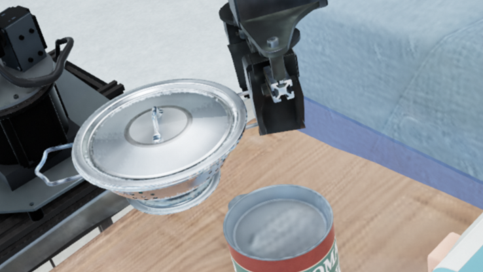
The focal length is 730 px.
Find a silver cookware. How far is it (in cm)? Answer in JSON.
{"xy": [175, 147], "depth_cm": 39.5}
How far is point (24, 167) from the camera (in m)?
0.676
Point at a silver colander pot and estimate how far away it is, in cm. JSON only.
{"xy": [187, 191], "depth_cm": 39.3}
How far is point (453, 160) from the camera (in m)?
0.635
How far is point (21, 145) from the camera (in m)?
0.665
